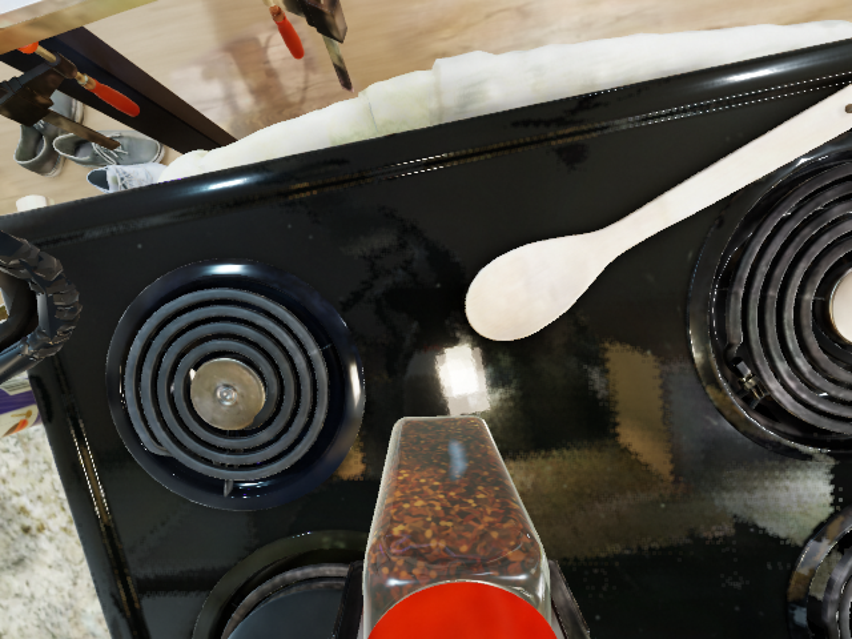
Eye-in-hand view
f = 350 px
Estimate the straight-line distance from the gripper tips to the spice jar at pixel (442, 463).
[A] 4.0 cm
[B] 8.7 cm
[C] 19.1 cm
A
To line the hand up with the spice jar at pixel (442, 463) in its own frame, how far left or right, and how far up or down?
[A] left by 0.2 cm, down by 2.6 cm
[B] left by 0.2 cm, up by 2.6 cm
B
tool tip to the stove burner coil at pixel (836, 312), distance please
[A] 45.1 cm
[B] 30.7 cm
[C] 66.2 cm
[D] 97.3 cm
B
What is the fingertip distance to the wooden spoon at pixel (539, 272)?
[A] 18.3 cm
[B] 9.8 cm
A
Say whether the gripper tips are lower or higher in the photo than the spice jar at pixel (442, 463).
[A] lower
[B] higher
A
